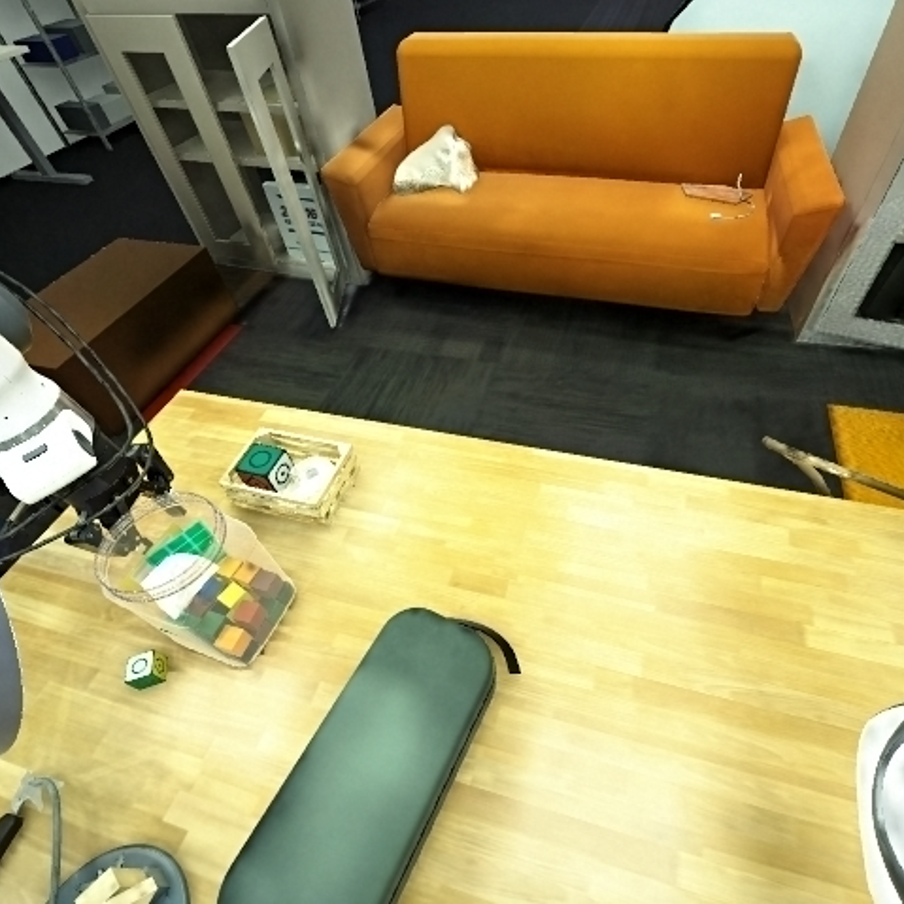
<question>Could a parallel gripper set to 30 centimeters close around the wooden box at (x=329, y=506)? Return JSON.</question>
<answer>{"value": true}</answer>
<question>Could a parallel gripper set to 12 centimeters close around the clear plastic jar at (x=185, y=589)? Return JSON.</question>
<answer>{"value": false}</answer>
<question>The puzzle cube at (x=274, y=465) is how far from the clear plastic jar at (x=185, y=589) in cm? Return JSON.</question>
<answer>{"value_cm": 27.4}</answer>
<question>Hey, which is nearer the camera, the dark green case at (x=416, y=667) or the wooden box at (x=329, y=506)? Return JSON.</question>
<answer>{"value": "dark green case"}</answer>
